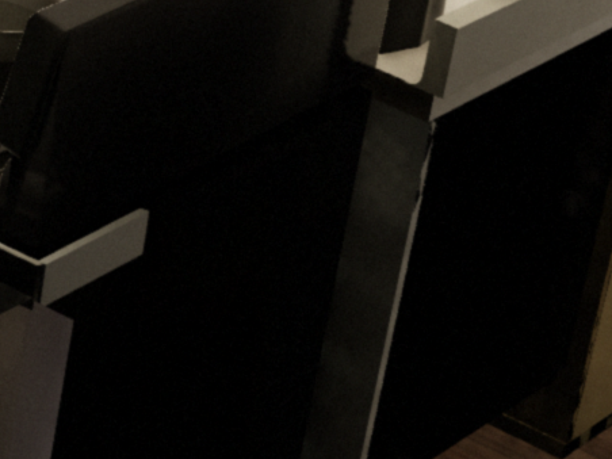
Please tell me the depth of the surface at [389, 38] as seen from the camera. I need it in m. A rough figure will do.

4.8

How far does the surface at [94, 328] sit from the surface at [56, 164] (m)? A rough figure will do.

0.3

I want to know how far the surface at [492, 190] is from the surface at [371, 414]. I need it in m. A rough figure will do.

0.4

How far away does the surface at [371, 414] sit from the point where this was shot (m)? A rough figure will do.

4.9

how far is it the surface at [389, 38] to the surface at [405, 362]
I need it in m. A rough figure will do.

0.5

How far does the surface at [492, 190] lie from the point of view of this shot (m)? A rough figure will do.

5.0

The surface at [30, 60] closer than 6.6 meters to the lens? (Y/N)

Y.

